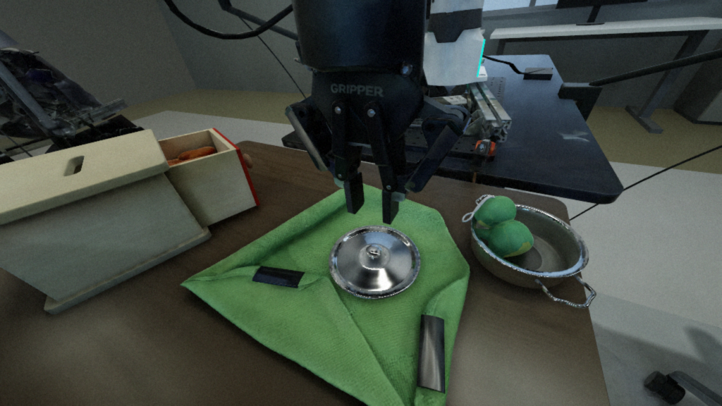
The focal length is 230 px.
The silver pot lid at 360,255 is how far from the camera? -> 25.2 centimetres.
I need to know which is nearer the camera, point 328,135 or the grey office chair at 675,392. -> Point 328,135.
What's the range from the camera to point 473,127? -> 43.4 centimetres.
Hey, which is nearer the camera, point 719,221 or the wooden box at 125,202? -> The wooden box at 125,202.
